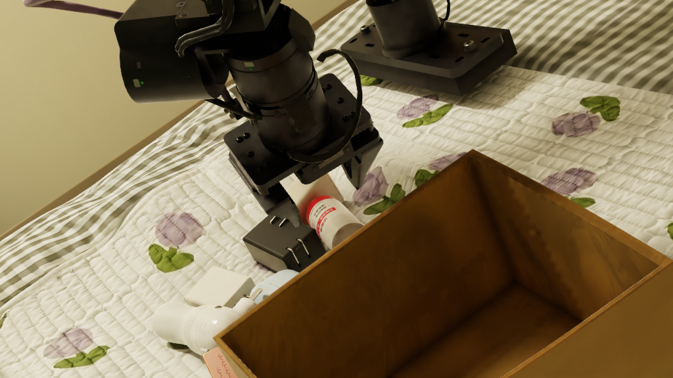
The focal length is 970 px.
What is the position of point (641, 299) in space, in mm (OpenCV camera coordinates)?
(163, 59, 516)

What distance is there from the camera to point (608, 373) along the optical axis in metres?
0.53

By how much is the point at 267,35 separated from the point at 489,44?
0.34 m

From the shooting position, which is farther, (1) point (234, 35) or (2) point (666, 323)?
(1) point (234, 35)

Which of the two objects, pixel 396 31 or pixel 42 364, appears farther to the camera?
pixel 396 31

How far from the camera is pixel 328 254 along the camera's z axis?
642mm

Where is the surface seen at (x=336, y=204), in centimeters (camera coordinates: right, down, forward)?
(0.0, 1.4, 87.3)

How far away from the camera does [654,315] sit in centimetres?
52.6

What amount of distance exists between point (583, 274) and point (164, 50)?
31.8 cm

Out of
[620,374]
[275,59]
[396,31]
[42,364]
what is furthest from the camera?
[396,31]

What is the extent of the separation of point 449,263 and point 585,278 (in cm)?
10.5

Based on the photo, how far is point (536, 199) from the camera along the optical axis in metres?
0.62

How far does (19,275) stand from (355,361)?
17.80 inches

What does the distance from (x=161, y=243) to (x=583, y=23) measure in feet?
1.58

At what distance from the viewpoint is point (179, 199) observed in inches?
38.92

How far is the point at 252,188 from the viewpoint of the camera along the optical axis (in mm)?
741

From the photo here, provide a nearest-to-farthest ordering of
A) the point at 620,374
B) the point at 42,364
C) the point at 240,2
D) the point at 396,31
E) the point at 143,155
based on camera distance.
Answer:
the point at 620,374, the point at 240,2, the point at 42,364, the point at 396,31, the point at 143,155

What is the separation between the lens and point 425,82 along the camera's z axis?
0.97 meters

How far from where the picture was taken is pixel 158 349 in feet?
2.82

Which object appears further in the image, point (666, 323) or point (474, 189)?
point (474, 189)

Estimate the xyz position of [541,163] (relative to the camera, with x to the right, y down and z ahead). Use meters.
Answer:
(0.172, -0.022, 0.810)

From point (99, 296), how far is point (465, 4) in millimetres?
549

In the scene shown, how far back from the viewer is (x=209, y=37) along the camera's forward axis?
0.62 m
